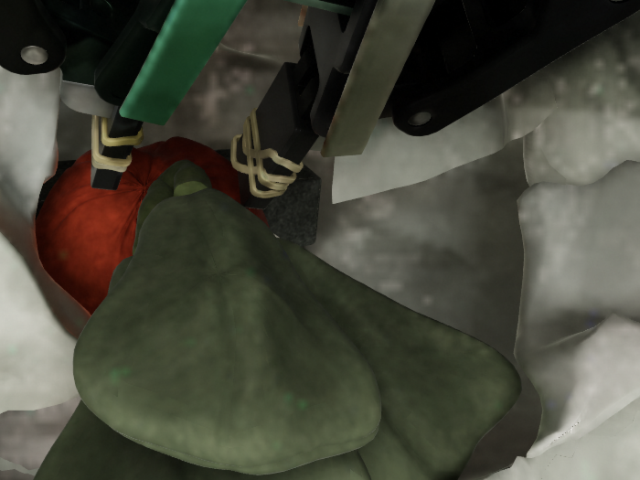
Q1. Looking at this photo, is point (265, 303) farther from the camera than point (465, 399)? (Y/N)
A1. N

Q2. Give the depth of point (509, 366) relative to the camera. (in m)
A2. 0.167

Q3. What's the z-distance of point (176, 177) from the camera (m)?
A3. 0.188

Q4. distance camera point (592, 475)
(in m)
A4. 0.156

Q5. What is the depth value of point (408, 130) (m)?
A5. 0.174

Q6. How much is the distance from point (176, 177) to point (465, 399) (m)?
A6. 0.090

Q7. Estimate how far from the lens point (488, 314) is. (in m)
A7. 0.290

